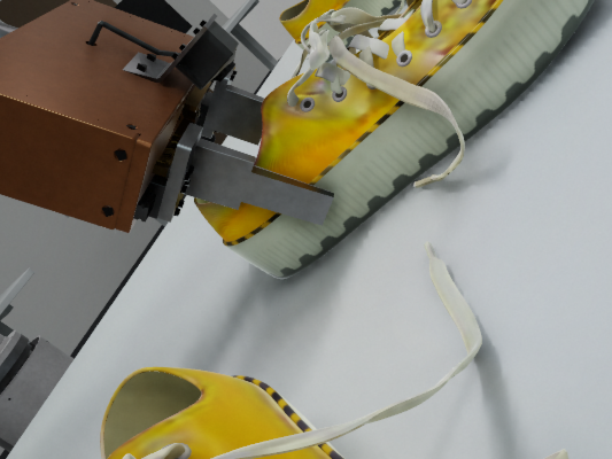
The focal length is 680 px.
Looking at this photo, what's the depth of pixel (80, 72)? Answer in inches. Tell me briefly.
Roughly 11.8 inches from the viewpoint.

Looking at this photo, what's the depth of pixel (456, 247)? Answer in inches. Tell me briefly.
Roughly 9.8 inches from the viewpoint.

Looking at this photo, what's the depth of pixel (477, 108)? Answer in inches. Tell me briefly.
Roughly 11.5 inches from the viewpoint.

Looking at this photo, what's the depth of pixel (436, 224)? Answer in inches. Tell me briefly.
Roughly 10.8 inches from the viewpoint.

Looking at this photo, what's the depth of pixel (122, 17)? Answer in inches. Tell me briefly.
Roughly 15.1 inches from the viewpoint.

